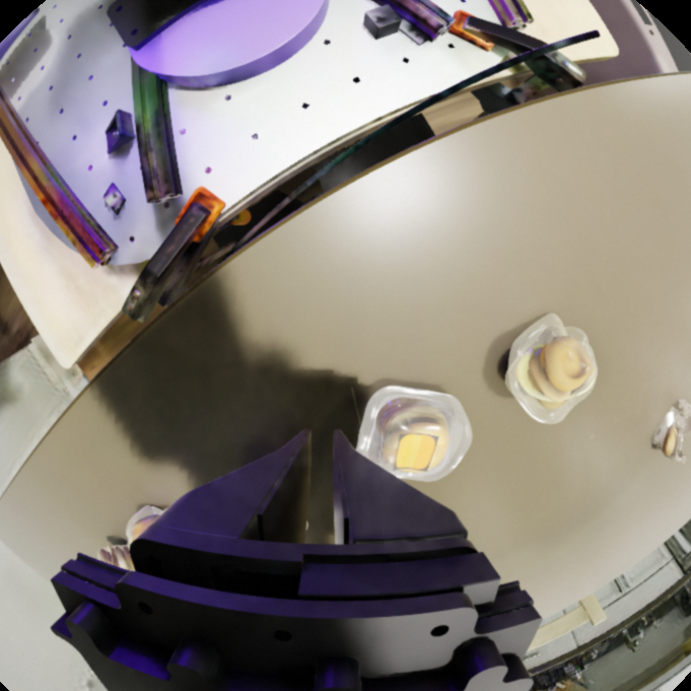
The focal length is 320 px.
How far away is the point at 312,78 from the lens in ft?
0.54

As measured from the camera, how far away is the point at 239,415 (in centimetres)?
13.7

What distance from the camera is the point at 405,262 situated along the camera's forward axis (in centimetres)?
11.3

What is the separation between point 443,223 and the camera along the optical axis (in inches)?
4.25

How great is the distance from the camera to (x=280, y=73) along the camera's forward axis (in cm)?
16.2

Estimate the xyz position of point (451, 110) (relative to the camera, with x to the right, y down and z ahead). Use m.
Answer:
(0.340, -0.764, 0.810)

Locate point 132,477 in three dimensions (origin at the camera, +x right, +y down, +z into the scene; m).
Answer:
(-0.130, 0.079, 0.154)

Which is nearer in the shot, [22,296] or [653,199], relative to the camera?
[653,199]

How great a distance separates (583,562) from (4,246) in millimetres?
733

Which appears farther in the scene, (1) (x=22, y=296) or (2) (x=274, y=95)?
(1) (x=22, y=296)

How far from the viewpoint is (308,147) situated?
0.18 meters

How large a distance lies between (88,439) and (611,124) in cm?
32.1

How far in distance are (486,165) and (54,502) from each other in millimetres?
372

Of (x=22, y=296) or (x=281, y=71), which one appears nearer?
(x=281, y=71)

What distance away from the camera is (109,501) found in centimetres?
16.5

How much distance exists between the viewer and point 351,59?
16.0 cm

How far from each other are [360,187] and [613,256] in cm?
12.1
